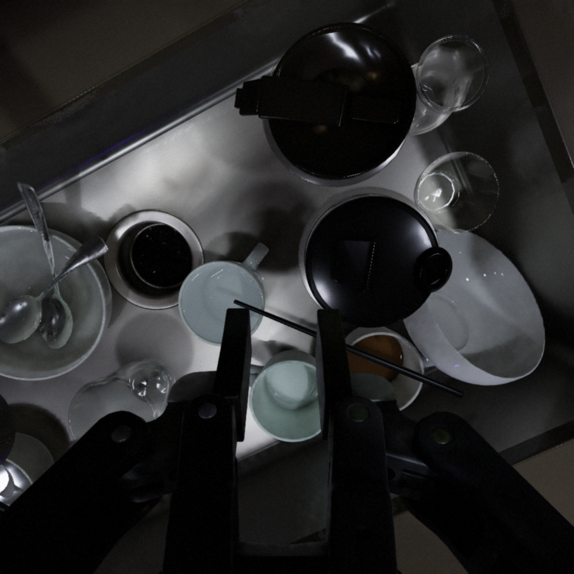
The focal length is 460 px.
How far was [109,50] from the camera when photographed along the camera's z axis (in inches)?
11.98

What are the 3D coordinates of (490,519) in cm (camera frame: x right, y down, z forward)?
(4.1, 4.7, 9.1)

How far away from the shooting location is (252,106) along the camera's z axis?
0.298m

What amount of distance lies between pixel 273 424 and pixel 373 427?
1.356ft

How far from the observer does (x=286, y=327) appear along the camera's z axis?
21.27 inches

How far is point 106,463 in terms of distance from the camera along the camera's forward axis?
0.322 ft

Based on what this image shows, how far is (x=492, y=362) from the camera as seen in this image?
47.0 centimetres

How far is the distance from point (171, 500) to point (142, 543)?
524mm

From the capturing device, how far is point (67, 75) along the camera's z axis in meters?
0.308

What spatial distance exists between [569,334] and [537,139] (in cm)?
20.9

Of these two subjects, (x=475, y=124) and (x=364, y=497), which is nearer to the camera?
(x=364, y=497)

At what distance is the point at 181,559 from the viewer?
0.079m

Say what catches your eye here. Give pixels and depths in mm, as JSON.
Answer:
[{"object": "small glass", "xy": [463, 177], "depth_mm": 470}, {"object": "silver spoon", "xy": [40, 221], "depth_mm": 435}, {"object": "utensil", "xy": [392, 365], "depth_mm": 460}]

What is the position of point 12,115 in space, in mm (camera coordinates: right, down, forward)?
(-188, -117, 313)

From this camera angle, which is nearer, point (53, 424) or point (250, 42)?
point (250, 42)

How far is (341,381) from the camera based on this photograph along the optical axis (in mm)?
121

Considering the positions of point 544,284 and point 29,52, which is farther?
point 544,284

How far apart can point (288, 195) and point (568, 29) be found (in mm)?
287
